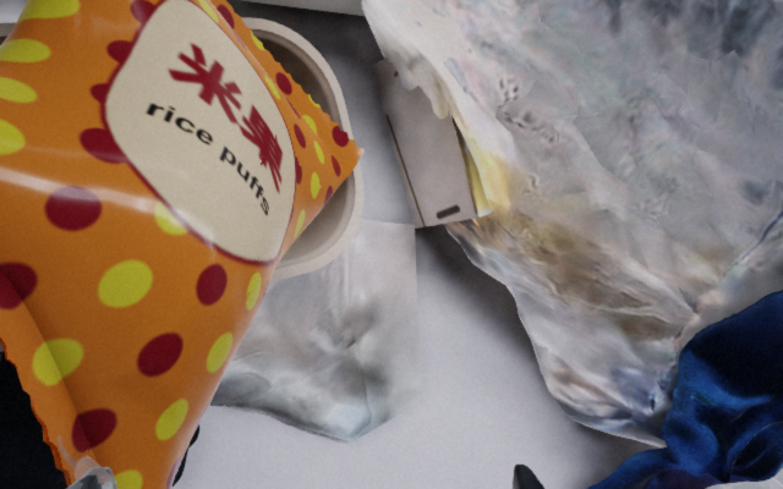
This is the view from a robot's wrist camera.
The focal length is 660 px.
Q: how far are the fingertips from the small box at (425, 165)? 27.1 centimetres
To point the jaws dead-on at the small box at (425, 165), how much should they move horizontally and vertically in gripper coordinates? right by 3.4 centimetres / down by 4.0 centimetres
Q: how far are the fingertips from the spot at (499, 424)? 32.1 centimetres
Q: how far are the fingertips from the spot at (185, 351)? 6.4 centimetres
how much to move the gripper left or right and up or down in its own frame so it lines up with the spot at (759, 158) right by 18.7 centimetres / down by 2.0 centimetres
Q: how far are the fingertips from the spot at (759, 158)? 28.8 centimetres
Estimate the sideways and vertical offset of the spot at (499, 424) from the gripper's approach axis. right by 8.2 centimetres / down by 19.9 centimetres
